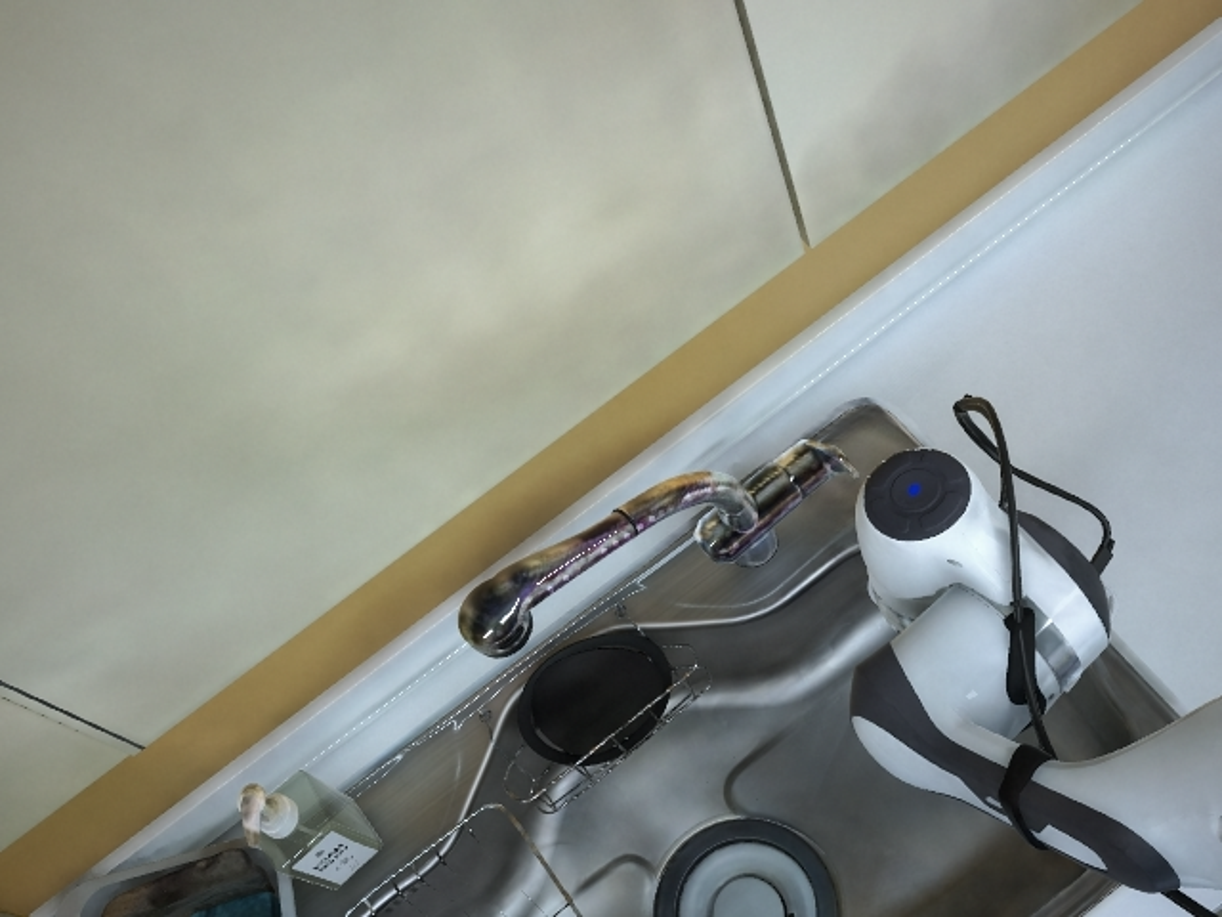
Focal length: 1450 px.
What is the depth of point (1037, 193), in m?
1.47
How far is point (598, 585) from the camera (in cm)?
144.0
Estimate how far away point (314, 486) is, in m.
0.63
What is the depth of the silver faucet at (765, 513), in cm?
135.9
